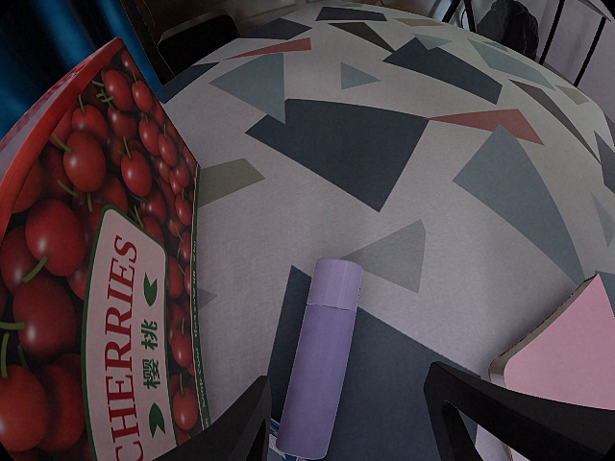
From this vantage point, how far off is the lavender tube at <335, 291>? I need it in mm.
It's about 98 millimetres away.
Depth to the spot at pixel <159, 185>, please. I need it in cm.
Depth: 12.4 centimetres.
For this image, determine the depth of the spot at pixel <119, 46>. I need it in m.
That's 0.086 metres.
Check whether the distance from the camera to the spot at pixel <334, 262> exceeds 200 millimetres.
No
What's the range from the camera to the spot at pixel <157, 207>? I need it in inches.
Close to 4.6 inches.
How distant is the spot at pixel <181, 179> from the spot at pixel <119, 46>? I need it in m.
It comes to 0.095 metres.
